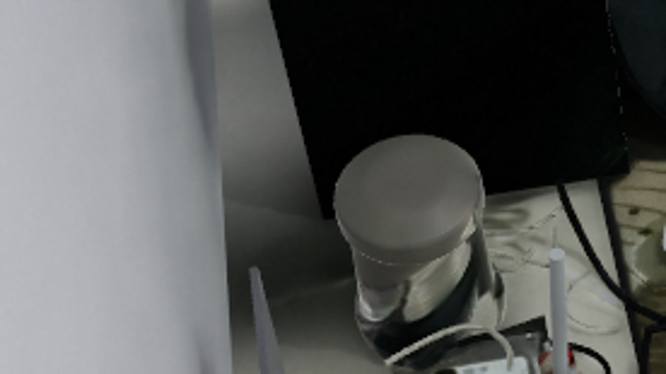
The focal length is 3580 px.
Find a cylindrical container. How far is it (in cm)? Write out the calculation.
Pixel: (416, 285)
Edges: (352, 256), (482, 228)
Size in pixels = √((482 − 352)² + (256 − 228)²) = 133 px
Real size ≈ 12.4 cm
Distance = focal length × real size ÷ size in pixels = 3580 × 12.4 ÷ 133 = 333.8 cm
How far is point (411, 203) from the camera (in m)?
3.304
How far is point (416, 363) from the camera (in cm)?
339.8
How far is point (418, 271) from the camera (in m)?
3.335
